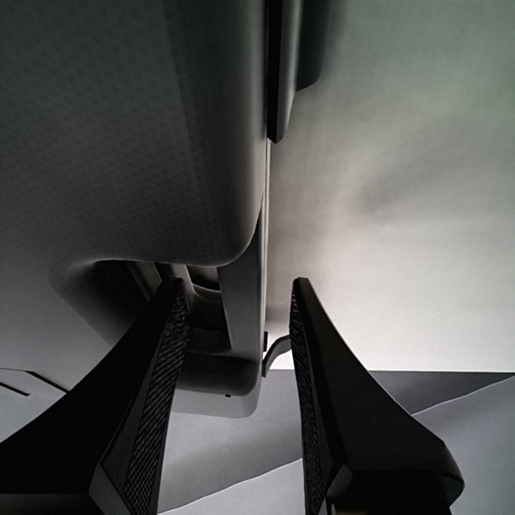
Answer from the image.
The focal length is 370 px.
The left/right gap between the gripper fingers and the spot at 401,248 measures 2.7 inches to the right.
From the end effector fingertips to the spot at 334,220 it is 2.0 inches.
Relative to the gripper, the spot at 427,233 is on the right.
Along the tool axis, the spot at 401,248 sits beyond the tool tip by 1.2 inches.
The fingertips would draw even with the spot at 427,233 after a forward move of 1.1 inches.
